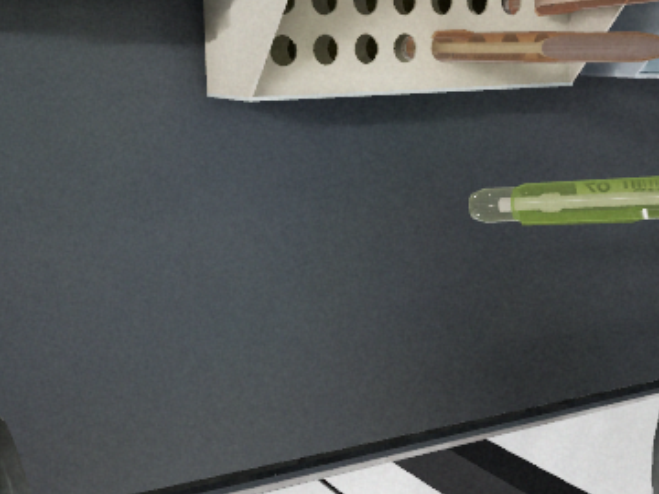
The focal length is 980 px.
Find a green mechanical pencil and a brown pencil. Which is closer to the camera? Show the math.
Green mechanical pencil: pixel (542, 200), depth ≈ 26.8 cm
Brown pencil: pixel (456, 46), depth ≈ 37.2 cm
Comparison: 26.8 < 37.2
Answer: green mechanical pencil
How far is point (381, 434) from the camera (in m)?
0.46
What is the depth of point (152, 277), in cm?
37.9
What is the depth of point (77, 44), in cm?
34.4
